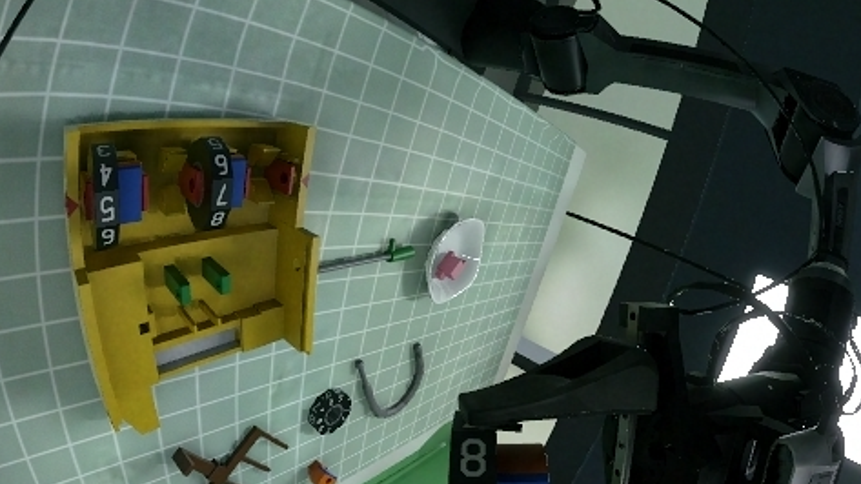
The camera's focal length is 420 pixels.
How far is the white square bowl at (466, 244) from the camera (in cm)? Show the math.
Real size ≈ 11.2 cm
Edge pixels: (455, 223), (455, 296)
Apparent size = 296 - 223 = 73 px
Depth = focal length * real size / apparent size = 420 * 11.2 / 73 = 64.4 cm
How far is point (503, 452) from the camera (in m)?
0.15
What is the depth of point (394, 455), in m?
0.76
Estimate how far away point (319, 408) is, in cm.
49.5
